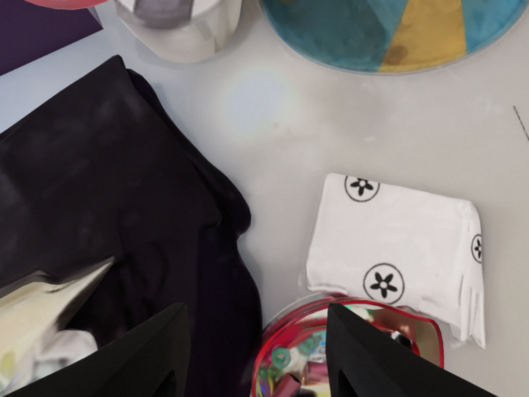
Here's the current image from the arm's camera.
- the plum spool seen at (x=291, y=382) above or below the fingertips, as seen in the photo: below
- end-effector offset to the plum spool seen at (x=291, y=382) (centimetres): 1.9 to the right, then 13.5 down, then 11.5 forward
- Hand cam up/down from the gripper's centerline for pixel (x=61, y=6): up
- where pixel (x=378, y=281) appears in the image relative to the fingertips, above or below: above
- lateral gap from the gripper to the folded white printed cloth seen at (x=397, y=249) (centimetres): 10.0 to the right
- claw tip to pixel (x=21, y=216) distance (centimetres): 16.8
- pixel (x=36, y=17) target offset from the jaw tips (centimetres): 16.9 to the left, then 9.5 up, then 23.3 forward
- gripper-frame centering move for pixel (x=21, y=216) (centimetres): 12.8 to the left, then 1.6 down
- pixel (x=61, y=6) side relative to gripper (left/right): left
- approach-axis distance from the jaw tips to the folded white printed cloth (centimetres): 17.2
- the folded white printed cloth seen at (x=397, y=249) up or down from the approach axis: down
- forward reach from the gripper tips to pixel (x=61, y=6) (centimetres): 0.8
